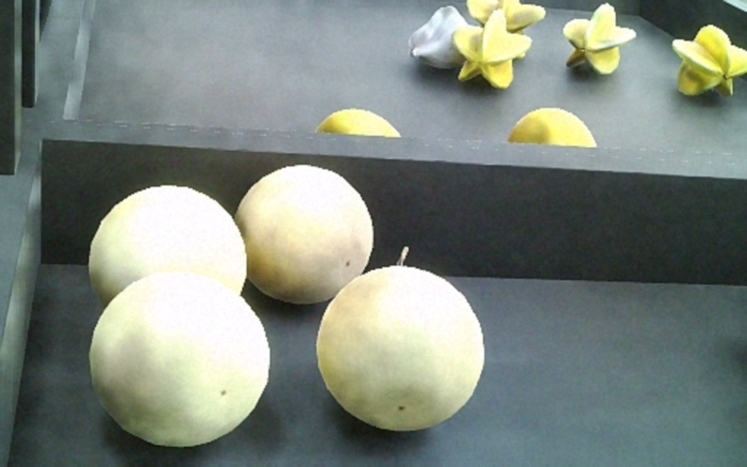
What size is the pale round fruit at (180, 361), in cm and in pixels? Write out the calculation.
Actual size ~ 7.1 cm
Edge pixels: (115, 296), (240, 421)
Size in the image = sqrt((240 - 115)**2 + (421 - 296)**2) = 177 px
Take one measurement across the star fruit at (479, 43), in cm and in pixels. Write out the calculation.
Actual size ~ 6.7 cm
Edge pixels: (462, 26), (511, 75)
Size in the image = sqrt((511 - 462)**2 + (75 - 26)**2) = 69 px
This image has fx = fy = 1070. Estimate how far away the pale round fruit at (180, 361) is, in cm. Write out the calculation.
Depth = focal length * actual size / size in the image = 1070 * 7.1 / 177 = 42.9 cm
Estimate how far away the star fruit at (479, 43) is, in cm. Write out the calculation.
Depth = focal length * actual size / size in the image = 1070 * 6.7 / 69 = 103.9 cm
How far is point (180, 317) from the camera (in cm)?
41.4
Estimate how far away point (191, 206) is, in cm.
49.7
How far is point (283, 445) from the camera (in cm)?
46.1
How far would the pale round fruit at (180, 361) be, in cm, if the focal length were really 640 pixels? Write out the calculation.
Depth = focal length * actual size / size in the image = 640 * 7.1 / 177 = 25.7 cm
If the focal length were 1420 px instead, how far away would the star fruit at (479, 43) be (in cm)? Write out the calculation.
Depth = focal length * actual size / size in the image = 1420 * 6.7 / 69 = 137.9 cm
